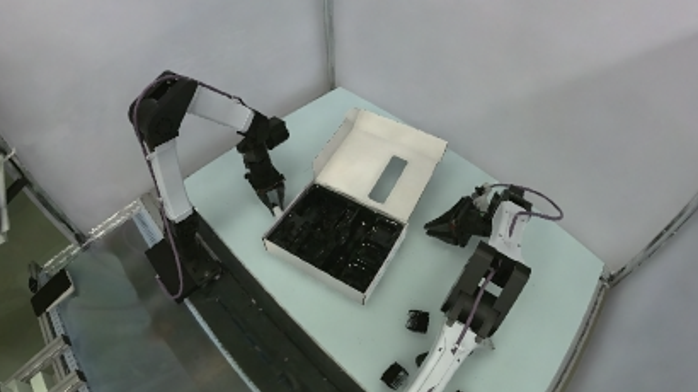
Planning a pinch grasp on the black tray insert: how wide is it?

about 10.1 inches

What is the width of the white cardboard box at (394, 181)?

about 10.9 inches

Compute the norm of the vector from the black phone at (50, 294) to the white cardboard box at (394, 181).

about 38.5 inches

